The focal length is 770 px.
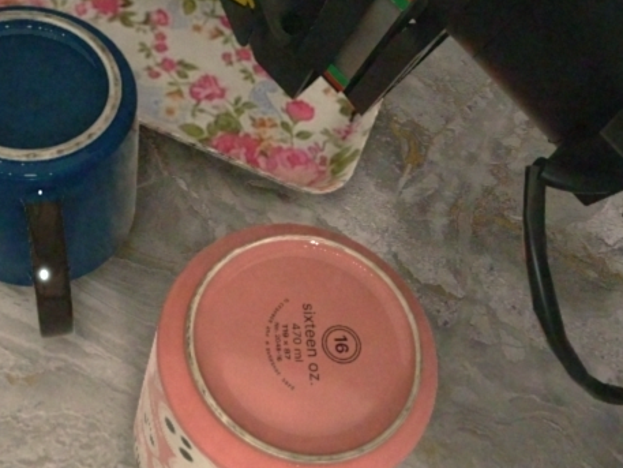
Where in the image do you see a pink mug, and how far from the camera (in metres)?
[229,415], 0.205 metres

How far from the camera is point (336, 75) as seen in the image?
18.7 cm

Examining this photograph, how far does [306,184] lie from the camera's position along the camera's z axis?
1.275 feet

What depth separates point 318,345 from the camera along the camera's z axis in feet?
0.735

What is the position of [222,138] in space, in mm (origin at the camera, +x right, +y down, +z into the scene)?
(-45, -48, 390)

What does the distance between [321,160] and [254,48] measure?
0.193 m

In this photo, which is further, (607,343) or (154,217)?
(607,343)

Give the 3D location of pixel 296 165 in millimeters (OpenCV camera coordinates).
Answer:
(-8, -34, 394)

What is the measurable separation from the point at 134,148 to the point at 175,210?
0.069m

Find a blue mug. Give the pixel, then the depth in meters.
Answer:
(32,90), 0.282 meters

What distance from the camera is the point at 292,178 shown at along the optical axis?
0.390m

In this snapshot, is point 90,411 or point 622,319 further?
point 622,319

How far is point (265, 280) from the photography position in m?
0.230

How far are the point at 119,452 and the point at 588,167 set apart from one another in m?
0.227

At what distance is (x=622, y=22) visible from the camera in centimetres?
13.7

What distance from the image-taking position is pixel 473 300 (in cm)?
38.7

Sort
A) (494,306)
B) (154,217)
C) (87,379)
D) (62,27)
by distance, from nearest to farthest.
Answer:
(62,27) → (87,379) → (154,217) → (494,306)

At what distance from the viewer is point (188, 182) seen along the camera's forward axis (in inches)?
14.85

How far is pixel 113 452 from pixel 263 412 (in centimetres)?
12.3
